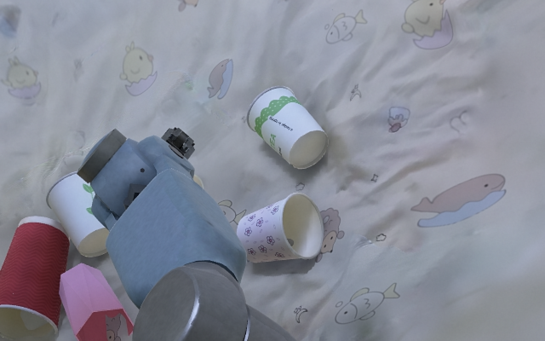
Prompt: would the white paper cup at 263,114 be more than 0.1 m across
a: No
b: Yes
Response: a

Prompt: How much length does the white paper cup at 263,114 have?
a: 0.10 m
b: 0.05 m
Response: a

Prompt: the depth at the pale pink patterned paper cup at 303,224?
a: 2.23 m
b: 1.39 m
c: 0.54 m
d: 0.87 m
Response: a

